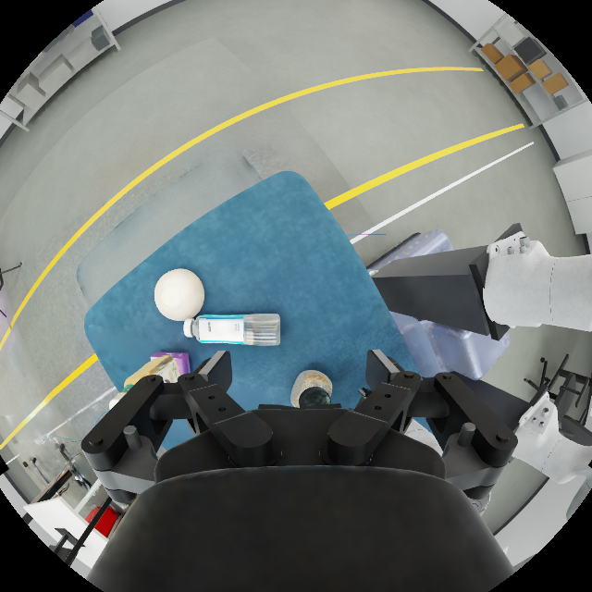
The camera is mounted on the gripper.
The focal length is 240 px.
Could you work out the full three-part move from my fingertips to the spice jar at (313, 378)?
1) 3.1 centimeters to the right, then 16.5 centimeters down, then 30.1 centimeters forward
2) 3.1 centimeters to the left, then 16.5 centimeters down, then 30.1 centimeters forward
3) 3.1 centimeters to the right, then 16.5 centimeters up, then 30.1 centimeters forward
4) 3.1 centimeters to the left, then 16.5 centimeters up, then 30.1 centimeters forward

1)

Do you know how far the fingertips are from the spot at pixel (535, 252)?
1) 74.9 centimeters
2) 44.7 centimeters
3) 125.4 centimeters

2)

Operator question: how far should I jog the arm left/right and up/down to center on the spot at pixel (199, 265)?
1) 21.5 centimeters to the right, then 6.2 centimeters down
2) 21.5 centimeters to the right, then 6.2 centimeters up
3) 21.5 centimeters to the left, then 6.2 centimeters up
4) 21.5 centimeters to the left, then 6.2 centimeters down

3)

